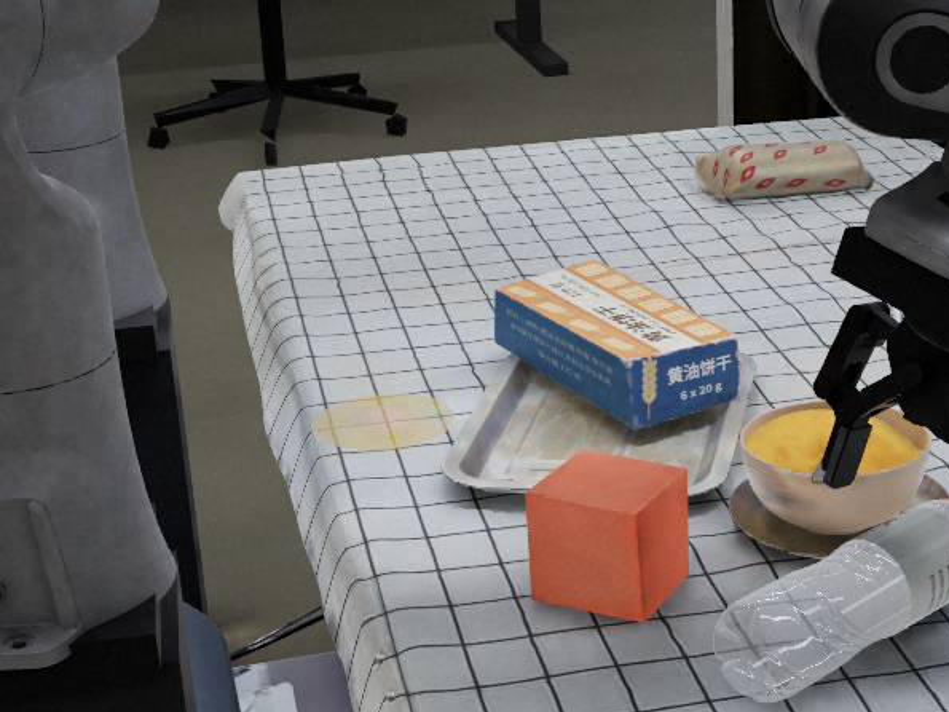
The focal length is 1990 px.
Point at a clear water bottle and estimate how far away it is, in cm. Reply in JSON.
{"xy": [895, 556], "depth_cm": 106.2}
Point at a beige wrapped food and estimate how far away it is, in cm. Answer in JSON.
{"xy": [826, 157], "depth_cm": 186.5}
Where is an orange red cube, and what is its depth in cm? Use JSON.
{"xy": [595, 559], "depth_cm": 110.7}
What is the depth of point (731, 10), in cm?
234.7
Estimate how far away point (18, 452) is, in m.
1.043
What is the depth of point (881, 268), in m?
0.986
